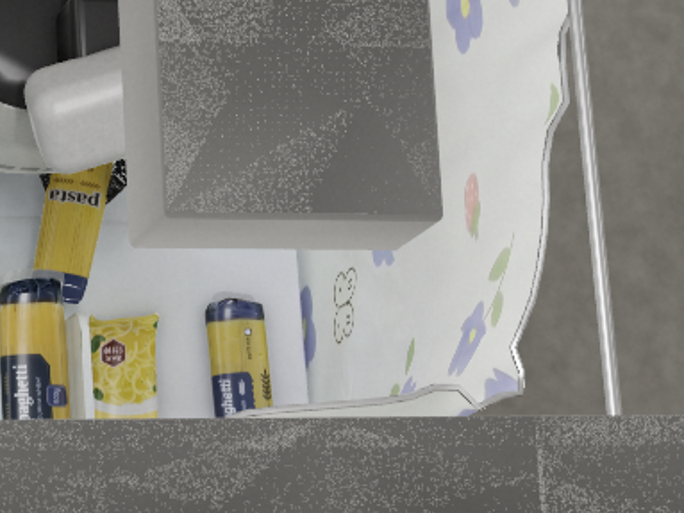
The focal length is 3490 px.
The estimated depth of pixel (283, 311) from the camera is 15 feet.
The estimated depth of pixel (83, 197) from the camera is 14 feet.
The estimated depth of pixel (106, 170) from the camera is 14 feet.
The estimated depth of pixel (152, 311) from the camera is 15 feet.
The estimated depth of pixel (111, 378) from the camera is 14 feet.
